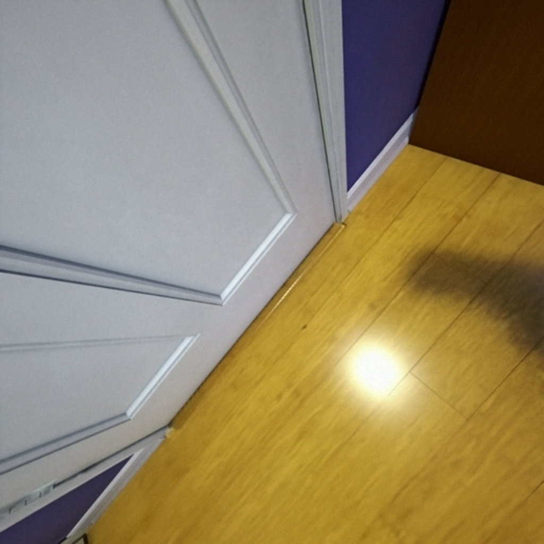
- Tell me the distance from the viewpoint to the spot at x=147, y=528. Give it in cm.
- about 66.9 cm
- What's the camera's distance to the spot at x=214, y=414? Give it in cm.
- about 67.8 cm
- Distance, the spot at x=147, y=528 to the spot at x=222, y=476? Give it in cm.
- about 35.0 cm
- Could you tell me how far apart the spot at x=39, y=342 and the spot at x=346, y=341 really are? Give it in cm.
- about 62.3 cm
- From where the camera stands, is the spot at x=222, y=476 or the spot at x=39, y=342 closer?
- the spot at x=39, y=342
- Relative to the camera, is the spot at x=212, y=18 farther off than the spot at x=346, y=341?
- no
- what is distance of the spot at x=207, y=227 to the camera
Give it in cm.
- about 33.2 cm
- Straight-line distance, the spot at x=207, y=227 to the spot at x=212, y=18? Give it in cm.
- about 22.3 cm
